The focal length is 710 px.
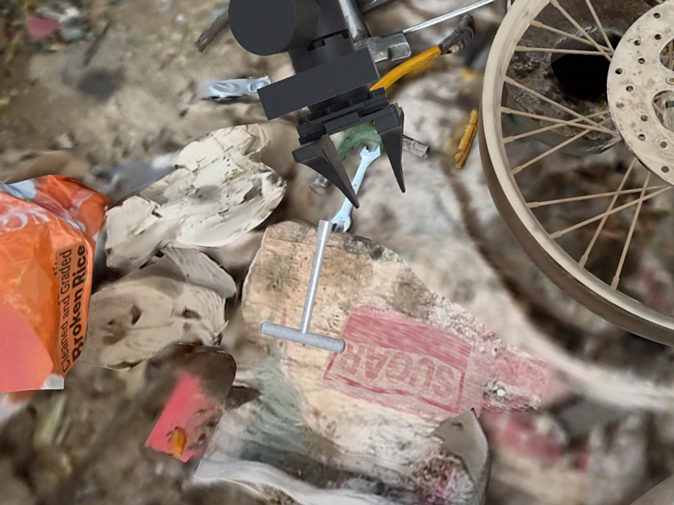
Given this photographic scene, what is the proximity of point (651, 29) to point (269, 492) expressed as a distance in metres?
0.648

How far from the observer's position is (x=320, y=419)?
806mm

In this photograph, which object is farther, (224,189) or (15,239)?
(224,189)

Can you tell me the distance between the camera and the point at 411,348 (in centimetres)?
77.5

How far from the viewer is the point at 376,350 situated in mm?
788

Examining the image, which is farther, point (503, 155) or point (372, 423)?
point (372, 423)

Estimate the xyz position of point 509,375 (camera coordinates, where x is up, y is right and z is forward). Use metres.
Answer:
(-0.132, 0.186, 0.760)

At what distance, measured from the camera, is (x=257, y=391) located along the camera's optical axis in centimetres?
82.8

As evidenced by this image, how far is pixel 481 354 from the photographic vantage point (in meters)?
0.766

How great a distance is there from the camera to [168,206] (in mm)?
902

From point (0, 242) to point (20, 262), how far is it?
32mm

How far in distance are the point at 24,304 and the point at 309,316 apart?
33.1 centimetres

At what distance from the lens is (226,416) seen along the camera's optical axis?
2.774 ft

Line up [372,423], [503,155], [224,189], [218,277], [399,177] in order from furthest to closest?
[224,189] > [218,277] > [372,423] > [503,155] > [399,177]

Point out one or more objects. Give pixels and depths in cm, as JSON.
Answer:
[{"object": "beige spoked wheel", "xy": [509, 208], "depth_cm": 74.4}, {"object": "dirty woven fabric", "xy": [285, 454], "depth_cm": 81.6}, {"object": "small red packaging", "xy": [192, 413], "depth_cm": 86.5}, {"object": "torn cardboard", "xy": [194, 305], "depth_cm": 84.5}, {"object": "crumpled paper", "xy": [235, 183], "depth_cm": 89.9}, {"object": "dark bar", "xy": [204, 39], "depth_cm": 101.6}]

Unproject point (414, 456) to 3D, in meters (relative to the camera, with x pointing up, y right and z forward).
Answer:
(-0.223, 0.084, 0.768)

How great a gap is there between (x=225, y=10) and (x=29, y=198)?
1.252 feet

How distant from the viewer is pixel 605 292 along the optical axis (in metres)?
0.659
